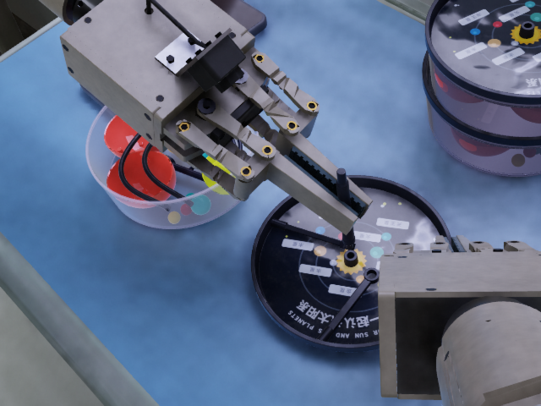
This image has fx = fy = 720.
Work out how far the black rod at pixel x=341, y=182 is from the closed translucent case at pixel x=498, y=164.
142 mm
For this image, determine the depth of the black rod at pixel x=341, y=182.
394 mm
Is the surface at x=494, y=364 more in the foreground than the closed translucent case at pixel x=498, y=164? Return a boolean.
True
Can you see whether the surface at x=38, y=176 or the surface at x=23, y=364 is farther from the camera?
The surface at x=23, y=364
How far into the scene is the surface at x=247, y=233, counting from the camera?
495 mm
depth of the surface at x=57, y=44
647 mm
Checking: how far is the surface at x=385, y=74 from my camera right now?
564 mm
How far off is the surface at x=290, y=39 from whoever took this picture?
605 mm
